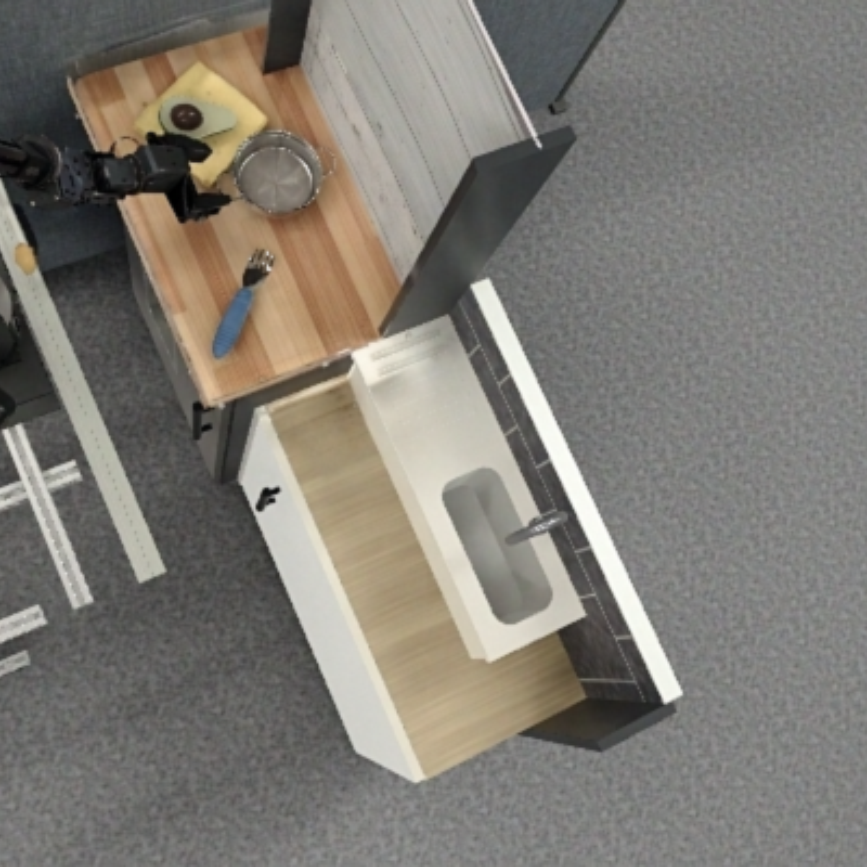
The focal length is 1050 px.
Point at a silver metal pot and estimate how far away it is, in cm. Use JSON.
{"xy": [269, 174], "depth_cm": 118.3}
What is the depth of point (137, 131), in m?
1.160
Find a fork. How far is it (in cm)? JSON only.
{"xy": [241, 302], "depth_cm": 113.0}
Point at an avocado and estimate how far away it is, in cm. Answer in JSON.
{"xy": [198, 115], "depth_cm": 113.6}
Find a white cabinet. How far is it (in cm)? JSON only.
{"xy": [287, 499], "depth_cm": 127.8}
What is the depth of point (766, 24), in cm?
211.9
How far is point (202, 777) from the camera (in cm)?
159.7
